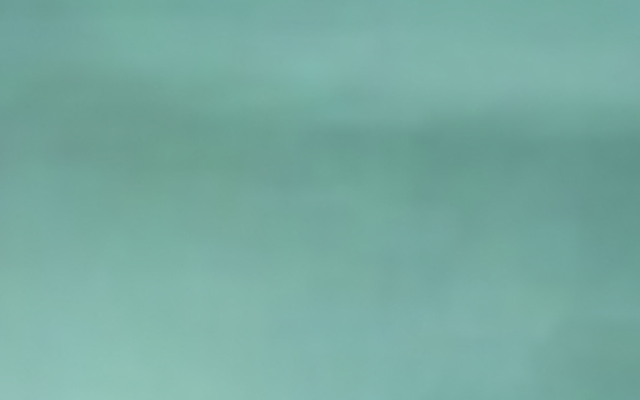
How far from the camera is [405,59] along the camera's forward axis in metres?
0.121

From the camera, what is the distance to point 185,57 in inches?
4.90

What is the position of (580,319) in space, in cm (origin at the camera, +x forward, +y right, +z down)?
(11.9, 2.2, 1.0)

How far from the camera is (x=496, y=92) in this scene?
0.120 meters

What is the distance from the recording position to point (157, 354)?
126 millimetres

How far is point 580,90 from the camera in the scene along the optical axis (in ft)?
0.388

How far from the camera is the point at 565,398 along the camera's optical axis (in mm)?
119

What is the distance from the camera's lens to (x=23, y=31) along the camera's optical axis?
0.127 metres

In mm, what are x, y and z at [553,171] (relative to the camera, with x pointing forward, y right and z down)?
(119, 19, -2)

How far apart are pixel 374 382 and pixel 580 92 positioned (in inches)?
1.18

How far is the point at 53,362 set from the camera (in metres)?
0.127

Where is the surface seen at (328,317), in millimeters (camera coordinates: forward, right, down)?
(123, 1, 10)

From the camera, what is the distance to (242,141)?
4.87 inches
